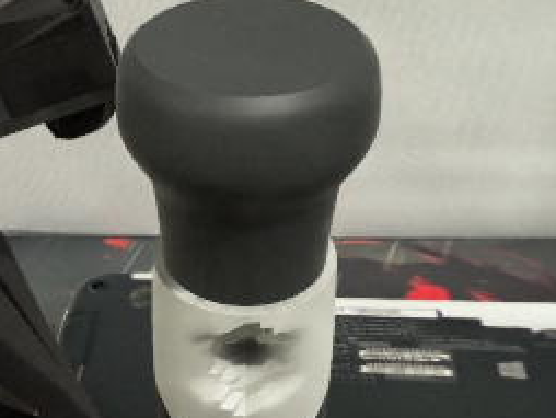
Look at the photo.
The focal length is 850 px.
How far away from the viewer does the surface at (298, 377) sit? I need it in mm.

About 70 mm.

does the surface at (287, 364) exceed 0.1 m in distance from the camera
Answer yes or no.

No.

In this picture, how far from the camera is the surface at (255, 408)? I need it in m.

That's 0.070 m.

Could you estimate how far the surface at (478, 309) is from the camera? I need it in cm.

Maybe 34.6 cm.

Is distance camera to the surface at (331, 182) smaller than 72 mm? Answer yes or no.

Yes.

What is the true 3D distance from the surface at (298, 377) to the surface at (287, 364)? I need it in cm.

0.2 cm or so.

